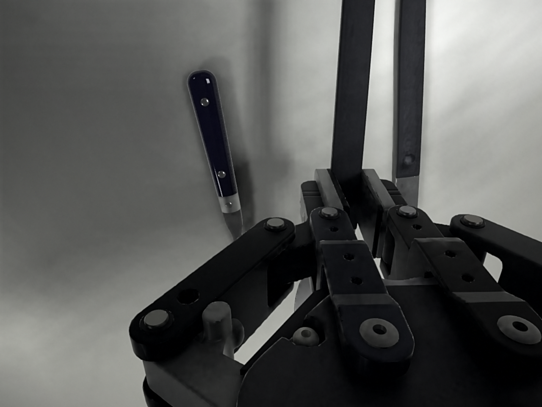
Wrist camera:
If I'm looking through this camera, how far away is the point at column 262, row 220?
121 mm from the camera.
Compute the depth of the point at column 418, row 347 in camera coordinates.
The camera is 75 mm from the point at column 418, row 347.
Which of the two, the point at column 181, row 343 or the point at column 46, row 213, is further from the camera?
The point at column 46, row 213, it's more distant.
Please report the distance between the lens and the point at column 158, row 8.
Approximately 183 mm.
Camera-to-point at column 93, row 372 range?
Depth: 299 mm.
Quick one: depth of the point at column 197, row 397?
75 mm, roughly.
